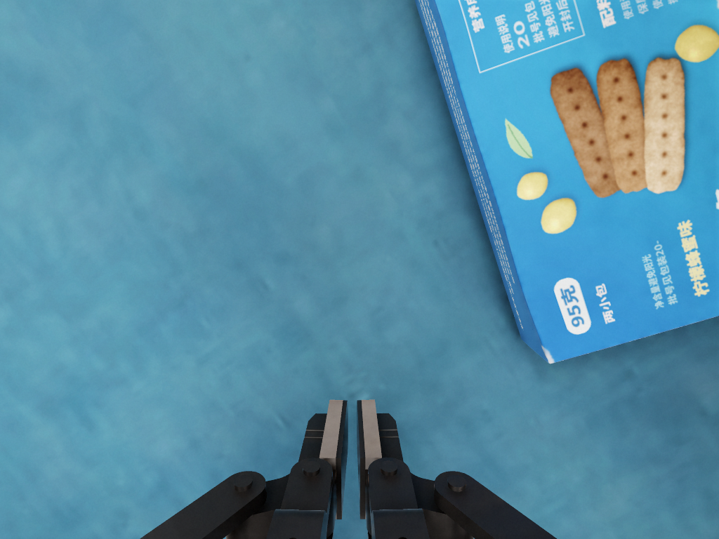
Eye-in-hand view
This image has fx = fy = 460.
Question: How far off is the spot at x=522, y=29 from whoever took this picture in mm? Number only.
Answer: 168

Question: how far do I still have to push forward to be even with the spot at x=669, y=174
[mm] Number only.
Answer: 24

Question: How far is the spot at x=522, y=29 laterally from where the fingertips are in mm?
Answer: 61 to the right

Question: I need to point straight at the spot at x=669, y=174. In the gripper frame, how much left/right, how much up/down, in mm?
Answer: 118 to the right, then 92 up

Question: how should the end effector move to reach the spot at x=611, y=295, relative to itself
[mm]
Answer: 100 to the right, then 47 up, then 20 forward

